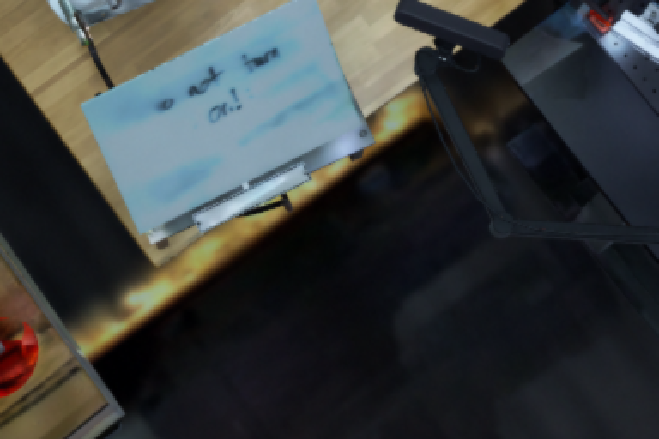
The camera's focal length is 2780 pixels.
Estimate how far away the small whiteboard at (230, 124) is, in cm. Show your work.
True size ~ 40.0 cm
Opposite edges: (115, 180), (343, 70)
Size in the image = sqrt((343 - 115)**2 + (180 - 70)**2) = 253 px
Depth = focal length * true size / size in the image = 2780 * 40.0 / 253 = 439.5 cm
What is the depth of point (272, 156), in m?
4.458
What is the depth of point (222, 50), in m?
4.284
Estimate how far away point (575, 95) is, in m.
4.684
